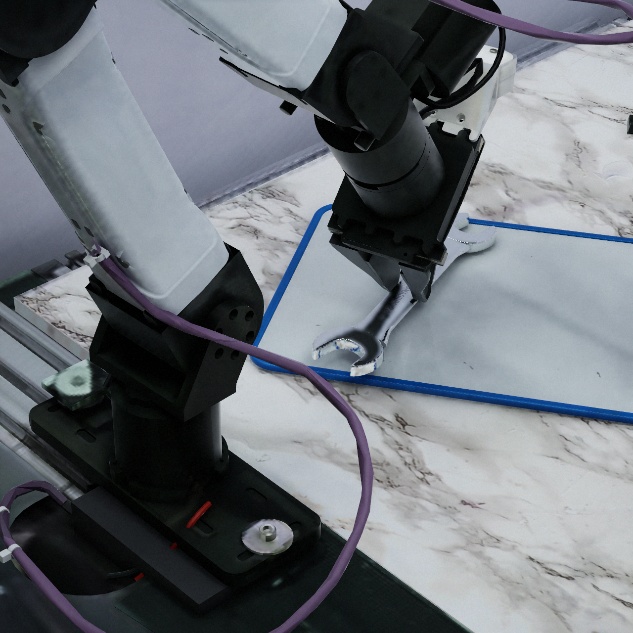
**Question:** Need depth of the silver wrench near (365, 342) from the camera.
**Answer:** roughly 115.3 cm

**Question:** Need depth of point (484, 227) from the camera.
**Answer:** roughly 130.7 cm

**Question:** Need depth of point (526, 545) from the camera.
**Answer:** roughly 103.0 cm

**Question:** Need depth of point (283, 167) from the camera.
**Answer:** roughly 141.8 cm

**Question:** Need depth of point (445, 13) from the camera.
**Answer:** roughly 104.8 cm

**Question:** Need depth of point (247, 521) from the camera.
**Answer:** roughly 101.6 cm

